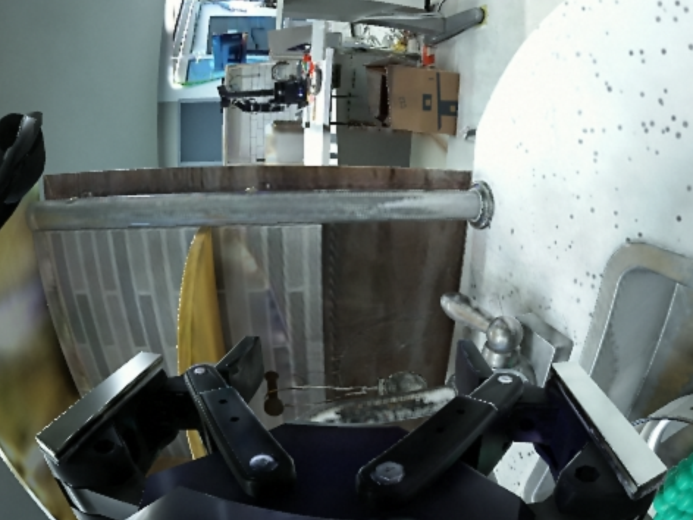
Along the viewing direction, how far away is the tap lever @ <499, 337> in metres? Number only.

0.210

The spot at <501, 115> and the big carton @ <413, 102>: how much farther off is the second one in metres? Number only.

1.039

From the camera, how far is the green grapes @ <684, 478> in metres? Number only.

0.120

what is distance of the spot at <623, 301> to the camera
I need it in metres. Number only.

0.166

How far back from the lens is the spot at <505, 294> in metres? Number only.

0.280

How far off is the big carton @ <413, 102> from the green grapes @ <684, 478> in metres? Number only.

1.415

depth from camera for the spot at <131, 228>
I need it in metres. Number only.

0.248

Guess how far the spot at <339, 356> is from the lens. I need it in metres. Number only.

0.355

